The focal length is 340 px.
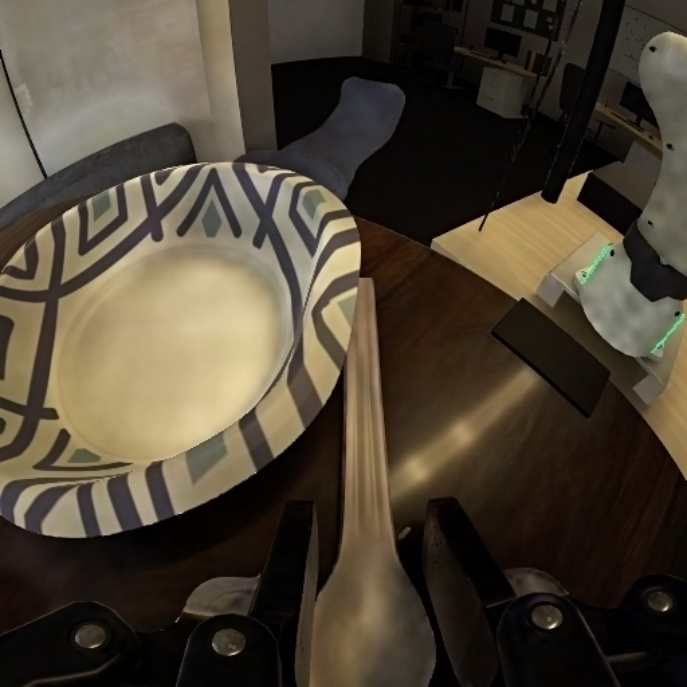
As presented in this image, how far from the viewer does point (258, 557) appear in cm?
7.9

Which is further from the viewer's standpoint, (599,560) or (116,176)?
(116,176)

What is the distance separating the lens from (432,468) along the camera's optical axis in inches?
3.71

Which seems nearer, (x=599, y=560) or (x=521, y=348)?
(x=599, y=560)

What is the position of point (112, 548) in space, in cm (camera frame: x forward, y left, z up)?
(7.5, 7.1, -6.2)

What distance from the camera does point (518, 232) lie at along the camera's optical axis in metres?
0.573

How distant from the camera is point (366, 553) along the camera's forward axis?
7.6 centimetres

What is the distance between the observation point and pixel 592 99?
16.87 inches

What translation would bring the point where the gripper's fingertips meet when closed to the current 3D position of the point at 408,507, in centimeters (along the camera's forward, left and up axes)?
(1.3, -1.2, 0.0)

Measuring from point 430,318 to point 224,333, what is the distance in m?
0.076

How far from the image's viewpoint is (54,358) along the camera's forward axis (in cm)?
10.2

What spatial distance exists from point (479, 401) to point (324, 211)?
0.079 meters

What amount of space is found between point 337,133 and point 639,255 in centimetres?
160.2

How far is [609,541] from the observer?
76mm

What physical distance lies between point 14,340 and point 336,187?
1346mm

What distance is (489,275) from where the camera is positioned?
0.500 m

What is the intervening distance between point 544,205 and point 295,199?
0.759 metres

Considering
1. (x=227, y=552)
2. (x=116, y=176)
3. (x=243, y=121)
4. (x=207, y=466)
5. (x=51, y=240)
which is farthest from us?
(x=243, y=121)

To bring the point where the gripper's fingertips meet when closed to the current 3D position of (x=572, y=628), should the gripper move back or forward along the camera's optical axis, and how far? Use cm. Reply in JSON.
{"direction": "back", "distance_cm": 4.9}

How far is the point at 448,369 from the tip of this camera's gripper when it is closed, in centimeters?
6.1

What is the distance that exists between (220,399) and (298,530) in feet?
0.186

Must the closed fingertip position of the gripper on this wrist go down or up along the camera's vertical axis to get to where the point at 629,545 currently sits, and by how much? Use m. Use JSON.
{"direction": "down", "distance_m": 0.023}

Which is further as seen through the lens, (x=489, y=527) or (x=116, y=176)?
(x=116, y=176)

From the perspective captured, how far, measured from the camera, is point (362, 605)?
0.070 meters

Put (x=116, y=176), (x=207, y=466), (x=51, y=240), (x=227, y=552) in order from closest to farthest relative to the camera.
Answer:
1. (x=207, y=466)
2. (x=227, y=552)
3. (x=51, y=240)
4. (x=116, y=176)

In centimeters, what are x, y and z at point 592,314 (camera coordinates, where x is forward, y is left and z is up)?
(37.9, -33.7, 3.9)

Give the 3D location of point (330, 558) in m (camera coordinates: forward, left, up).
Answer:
(0.079, 0.003, -0.058)
